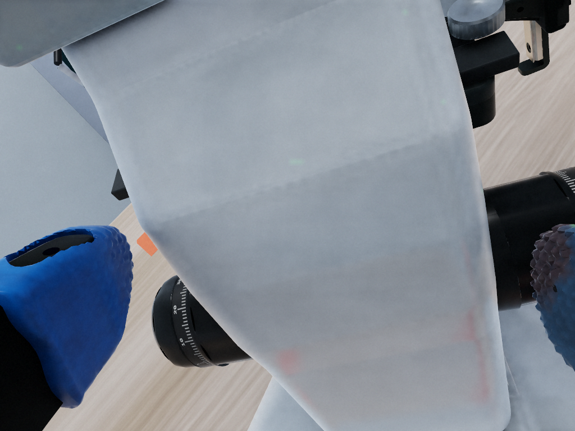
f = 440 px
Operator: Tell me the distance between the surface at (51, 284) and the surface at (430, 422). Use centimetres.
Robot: 14.4
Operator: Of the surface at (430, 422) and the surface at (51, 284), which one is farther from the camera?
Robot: surface at (430, 422)
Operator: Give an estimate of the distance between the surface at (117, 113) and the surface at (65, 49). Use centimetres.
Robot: 1.5
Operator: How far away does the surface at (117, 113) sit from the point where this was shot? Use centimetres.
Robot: 9.0
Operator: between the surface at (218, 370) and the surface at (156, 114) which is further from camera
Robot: surface at (218, 370)
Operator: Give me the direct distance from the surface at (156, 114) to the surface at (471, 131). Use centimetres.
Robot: 6.1
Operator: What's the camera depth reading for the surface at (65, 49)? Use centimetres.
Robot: 8.7
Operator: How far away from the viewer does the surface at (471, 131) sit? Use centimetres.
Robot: 8.2
